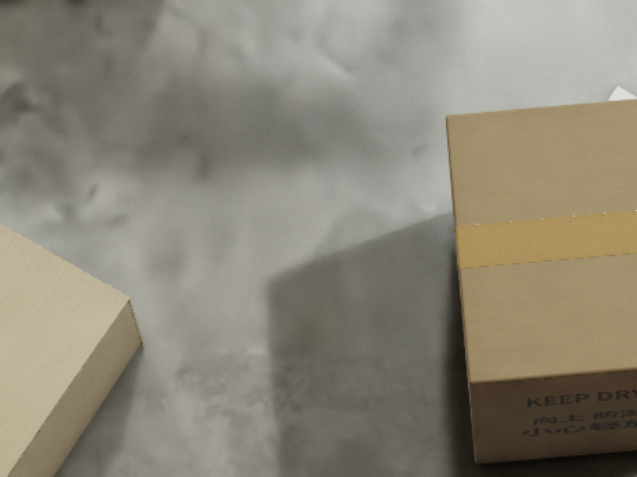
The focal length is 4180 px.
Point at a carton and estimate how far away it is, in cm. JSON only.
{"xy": [595, 183], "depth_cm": 432.8}
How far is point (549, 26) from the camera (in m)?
4.685
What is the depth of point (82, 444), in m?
4.526
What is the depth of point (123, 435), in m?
4.529
